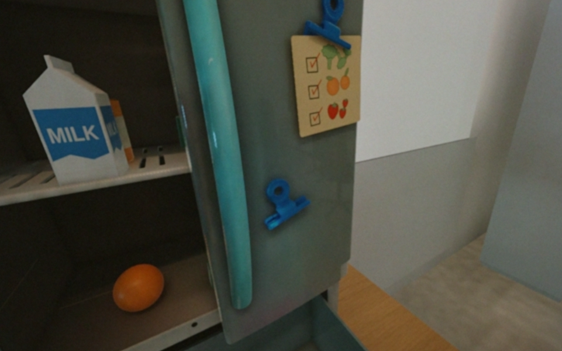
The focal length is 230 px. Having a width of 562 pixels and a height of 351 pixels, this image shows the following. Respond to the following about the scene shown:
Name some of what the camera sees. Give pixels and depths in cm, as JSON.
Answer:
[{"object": "blue clip magnet", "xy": [288, 210], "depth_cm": 21.6}, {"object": "checklist note", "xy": [319, 106], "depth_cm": 21.0}, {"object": "toy milk carton", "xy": [96, 147], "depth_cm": 19.5}, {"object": "rounded orange toy", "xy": [144, 289], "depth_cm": 25.3}]

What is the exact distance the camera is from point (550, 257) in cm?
124.4

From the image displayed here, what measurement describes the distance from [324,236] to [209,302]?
159mm

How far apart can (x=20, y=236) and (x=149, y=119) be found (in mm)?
192

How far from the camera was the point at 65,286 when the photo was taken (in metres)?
0.309

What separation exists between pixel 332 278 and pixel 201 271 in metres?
0.182

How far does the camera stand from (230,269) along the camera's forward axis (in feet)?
0.633

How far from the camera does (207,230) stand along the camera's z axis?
0.193 metres

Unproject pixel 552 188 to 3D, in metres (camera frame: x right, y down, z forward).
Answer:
(1.465, 0.071, 1.190)

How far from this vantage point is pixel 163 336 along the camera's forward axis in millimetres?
241

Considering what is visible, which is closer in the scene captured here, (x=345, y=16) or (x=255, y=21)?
(x=255, y=21)

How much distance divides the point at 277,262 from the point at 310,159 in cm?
11.2

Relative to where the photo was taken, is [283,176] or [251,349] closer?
[283,176]

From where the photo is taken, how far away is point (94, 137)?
192 millimetres

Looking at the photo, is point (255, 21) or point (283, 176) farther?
point (283, 176)

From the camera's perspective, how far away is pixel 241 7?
0.525ft

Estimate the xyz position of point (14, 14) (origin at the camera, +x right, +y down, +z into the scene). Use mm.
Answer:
(-289, -175, 258)

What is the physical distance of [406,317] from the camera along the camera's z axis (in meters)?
0.466
